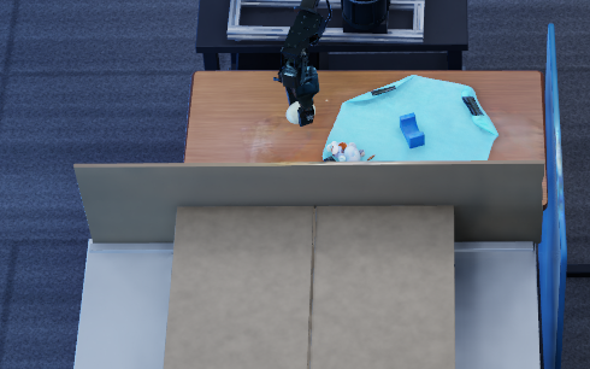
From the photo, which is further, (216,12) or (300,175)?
(216,12)

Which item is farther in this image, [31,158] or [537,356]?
[31,158]

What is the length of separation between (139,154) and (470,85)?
110.0 centimetres

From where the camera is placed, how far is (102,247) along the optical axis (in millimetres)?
4476

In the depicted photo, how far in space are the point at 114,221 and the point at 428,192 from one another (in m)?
0.581

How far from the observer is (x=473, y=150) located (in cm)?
444.4

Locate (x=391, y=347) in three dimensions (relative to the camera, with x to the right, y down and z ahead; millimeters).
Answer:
(166, 280, 4135)

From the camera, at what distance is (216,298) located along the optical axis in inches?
166.29

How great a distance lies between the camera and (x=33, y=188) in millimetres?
5360

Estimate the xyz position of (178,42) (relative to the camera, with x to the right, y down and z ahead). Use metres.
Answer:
(-0.271, -0.330, 5.627)

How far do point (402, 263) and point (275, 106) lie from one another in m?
0.465

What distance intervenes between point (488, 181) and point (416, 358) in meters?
0.360

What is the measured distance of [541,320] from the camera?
5055 millimetres

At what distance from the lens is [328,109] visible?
4.532 m

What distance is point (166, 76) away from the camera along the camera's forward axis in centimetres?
556.0

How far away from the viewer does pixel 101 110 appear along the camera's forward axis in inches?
216.61

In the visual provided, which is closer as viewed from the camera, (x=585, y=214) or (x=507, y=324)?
(x=507, y=324)

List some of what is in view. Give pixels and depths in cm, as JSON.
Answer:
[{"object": "long upright panel", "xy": [476, 199], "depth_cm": 431.4}, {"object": "blue block", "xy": [409, 124], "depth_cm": 447.2}]
